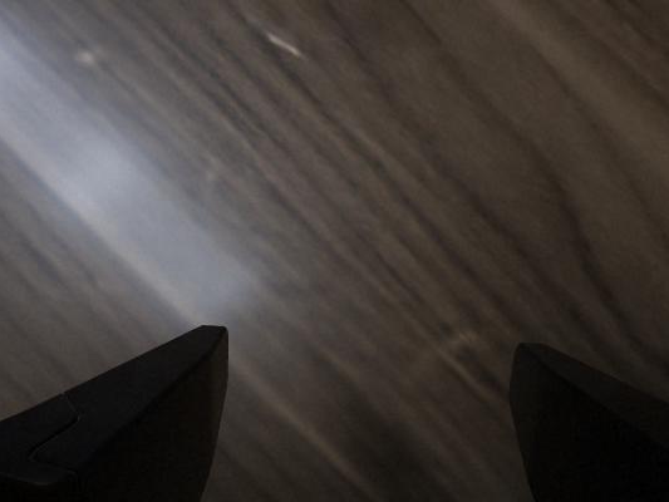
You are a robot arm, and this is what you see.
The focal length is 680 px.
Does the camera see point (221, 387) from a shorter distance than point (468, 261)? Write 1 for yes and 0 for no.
1

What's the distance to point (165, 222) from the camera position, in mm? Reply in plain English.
Looking through the camera, point (165, 222) is about 160mm away.

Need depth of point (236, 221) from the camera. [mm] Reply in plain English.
Point (236, 221) appears at a camera distance of 160mm.

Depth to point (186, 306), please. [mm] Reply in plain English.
The z-distance from the camera to point (186, 306) is 159mm.

